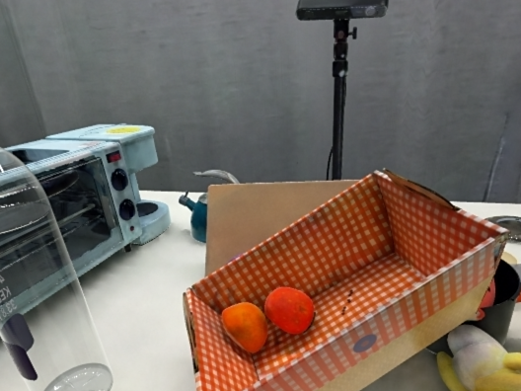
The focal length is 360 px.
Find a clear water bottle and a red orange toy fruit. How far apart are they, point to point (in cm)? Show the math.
Clear water bottle: pixel (15, 214), depth ≈ 27.1 cm
Red orange toy fruit: pixel (289, 304), depth ≈ 37.9 cm
Gap across the image ≈ 23.1 cm
Depth gap = 37.9 − 27.1 = 10.8 cm
Distance = √(gap across the image² + depth gap²) = √(23.1² + 10.8²) = 25.5 cm
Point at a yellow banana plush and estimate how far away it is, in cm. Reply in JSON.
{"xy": [480, 383], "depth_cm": 31.6}
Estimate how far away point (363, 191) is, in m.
0.412
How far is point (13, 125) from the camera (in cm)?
150.9
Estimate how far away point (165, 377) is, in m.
0.401
